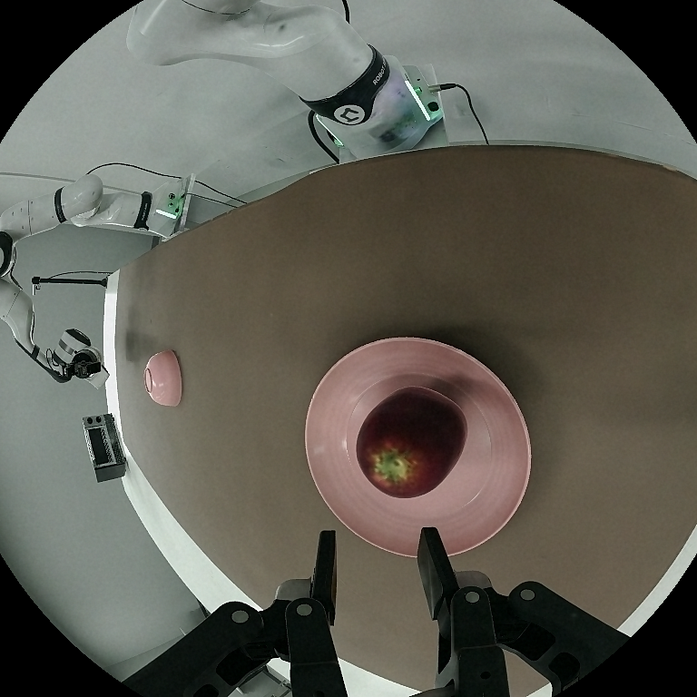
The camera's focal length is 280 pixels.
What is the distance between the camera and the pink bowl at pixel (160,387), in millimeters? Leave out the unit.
445

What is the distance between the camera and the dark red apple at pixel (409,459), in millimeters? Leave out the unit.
142

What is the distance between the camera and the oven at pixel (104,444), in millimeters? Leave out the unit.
946

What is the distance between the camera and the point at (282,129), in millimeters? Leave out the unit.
873

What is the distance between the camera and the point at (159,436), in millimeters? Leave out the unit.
595

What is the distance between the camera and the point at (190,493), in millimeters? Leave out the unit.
513

